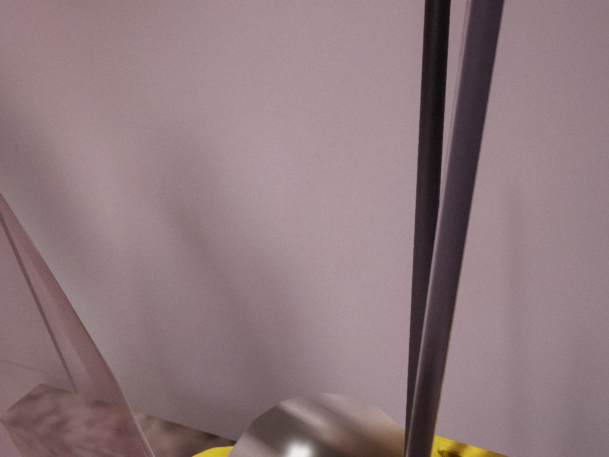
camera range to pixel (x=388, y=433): 6.8 centimeters
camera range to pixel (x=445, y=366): 4.5 centimeters
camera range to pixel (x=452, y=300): 4.2 centimeters
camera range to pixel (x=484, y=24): 3.3 centimeters
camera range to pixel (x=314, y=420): 7.1 centimeters
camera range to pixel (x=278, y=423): 7.1 centimeters
